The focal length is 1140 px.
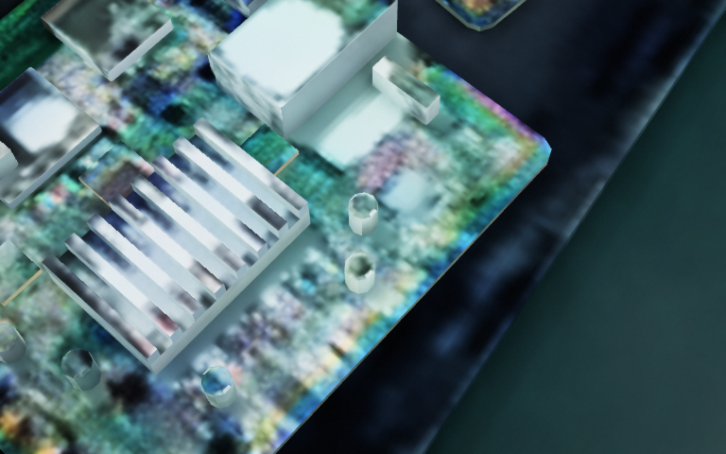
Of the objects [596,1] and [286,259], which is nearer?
[286,259]

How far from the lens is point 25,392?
0.717ft

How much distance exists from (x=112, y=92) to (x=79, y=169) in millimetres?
20

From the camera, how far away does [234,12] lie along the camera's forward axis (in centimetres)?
25.7

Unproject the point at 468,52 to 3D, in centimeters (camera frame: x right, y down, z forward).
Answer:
(2.4, -3.9, 25.5)

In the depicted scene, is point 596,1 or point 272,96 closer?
point 272,96

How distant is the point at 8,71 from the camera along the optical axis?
251 mm

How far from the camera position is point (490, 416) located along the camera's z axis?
22.4 cm

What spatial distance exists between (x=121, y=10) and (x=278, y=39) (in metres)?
0.040

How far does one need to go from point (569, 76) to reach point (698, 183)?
3.6cm

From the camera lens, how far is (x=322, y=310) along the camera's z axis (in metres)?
0.225

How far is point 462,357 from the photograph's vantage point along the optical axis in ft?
0.732

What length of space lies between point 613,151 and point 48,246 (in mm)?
119

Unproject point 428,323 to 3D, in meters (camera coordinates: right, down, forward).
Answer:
(0.013, 0.019, 0.226)

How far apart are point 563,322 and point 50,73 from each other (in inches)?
4.84

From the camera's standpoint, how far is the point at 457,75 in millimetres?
249

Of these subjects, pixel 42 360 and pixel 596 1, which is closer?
pixel 42 360

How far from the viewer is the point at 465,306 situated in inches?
8.97

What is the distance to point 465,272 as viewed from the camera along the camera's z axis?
0.231 m

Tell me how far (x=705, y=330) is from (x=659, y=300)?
0.036 ft

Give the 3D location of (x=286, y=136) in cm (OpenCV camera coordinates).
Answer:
(-1.6, -1.9, 24.2)
